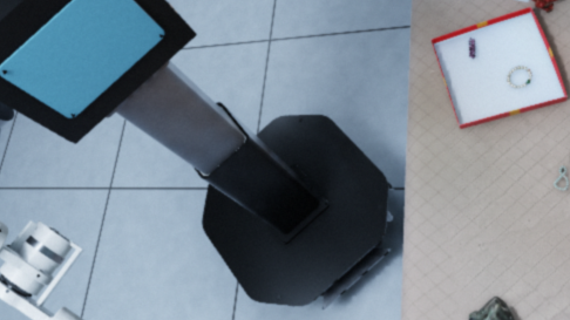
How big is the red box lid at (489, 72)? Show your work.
Real span: about 26.8 cm
Edge pixels: (447, 86), (552, 52)
Span in the image = sqrt((552 - 447)^2 + (86 - 52)^2) = 110 px
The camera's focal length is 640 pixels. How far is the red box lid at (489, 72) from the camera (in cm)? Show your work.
Distance from the camera = focal length * real span / span in the image = 640 * 26.8 / 110 = 155.9 cm
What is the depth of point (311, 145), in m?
1.943
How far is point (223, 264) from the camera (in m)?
2.172
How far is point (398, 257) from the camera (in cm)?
195.8
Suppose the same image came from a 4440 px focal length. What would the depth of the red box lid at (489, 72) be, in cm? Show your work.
Distance from the camera = focal length * real span / span in the image = 4440 * 26.8 / 110 = 1081.7 cm
